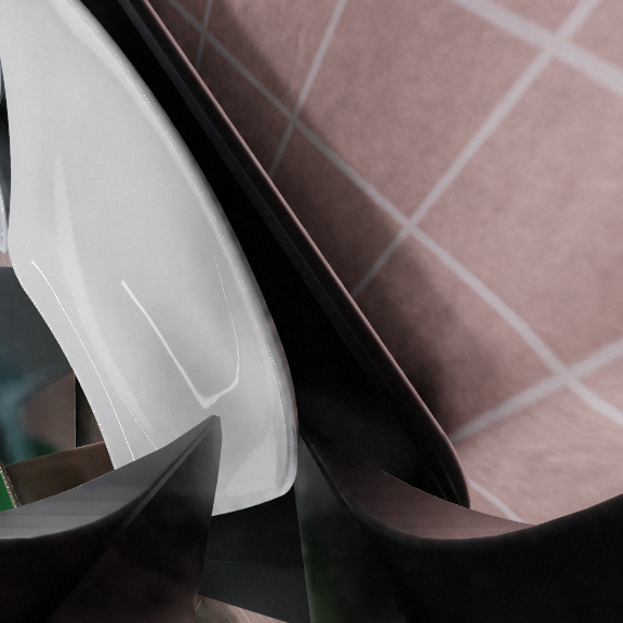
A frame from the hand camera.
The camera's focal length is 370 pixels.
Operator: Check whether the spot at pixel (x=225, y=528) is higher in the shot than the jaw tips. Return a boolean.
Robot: False.
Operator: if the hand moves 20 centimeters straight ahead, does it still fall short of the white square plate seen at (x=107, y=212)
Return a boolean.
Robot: false
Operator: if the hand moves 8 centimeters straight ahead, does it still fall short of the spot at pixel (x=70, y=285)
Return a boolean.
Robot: true
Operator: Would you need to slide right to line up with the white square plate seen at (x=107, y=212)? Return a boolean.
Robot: false
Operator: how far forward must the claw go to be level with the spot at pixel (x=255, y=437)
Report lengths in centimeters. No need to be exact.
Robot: Roughly 1 centimeter.
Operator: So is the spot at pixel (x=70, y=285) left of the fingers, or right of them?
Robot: Hmm, left.
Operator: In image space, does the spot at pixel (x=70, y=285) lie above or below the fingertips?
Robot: The spot at pixel (x=70, y=285) appears above the fingertips in the photo.
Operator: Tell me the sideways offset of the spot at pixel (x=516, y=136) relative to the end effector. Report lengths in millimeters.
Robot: Best guess: 52 millimeters right.
